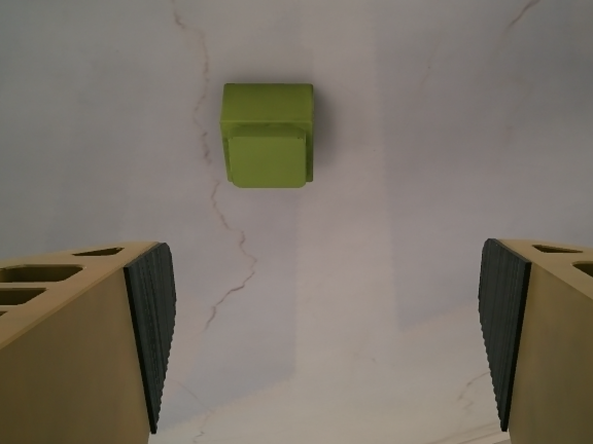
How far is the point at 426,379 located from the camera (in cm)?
45.1

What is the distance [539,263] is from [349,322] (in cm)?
30.7

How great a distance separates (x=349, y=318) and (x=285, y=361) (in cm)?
6.0

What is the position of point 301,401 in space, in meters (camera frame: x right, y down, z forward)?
(0.003, 0.115, 0.477)

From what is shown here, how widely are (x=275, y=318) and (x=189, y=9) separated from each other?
7.70 inches

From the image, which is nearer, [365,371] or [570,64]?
[570,64]

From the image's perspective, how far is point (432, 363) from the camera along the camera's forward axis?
0.433 metres

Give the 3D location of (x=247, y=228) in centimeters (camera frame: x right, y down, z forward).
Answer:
(-2.2, 0.3, 33.3)

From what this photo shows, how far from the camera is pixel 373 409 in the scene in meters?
0.486

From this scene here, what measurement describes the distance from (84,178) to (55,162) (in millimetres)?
13

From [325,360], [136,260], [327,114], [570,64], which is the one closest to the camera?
[136,260]

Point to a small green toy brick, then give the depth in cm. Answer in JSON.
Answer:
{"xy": [264, 139], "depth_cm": 25.2}

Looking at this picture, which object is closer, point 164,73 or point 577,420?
point 577,420

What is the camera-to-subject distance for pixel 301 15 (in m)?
0.242

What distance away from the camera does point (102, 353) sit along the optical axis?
0.089 metres

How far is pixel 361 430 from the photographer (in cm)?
51.3

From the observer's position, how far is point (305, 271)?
0.360 m

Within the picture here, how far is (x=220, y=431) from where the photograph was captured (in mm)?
517
